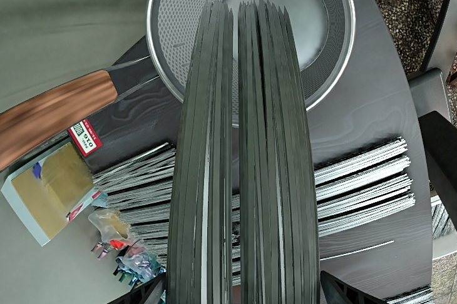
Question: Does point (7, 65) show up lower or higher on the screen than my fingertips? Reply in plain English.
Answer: In the picture, point (7, 65) appears higher than the fingertips.

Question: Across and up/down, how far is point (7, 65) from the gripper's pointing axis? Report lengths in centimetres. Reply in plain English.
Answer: To line the gripper up with point (7, 65) in its own frame, it should move 24.1 centimetres left and 11.8 centimetres up.

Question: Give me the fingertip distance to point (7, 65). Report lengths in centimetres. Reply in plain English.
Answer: Point (7, 65) is located 28.3 centimetres from the end effector's fingertips.

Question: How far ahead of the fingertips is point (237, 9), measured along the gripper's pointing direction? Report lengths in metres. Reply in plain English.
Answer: The along-axis distance from the fingertips to point (237, 9) works out to 0.244 metres.

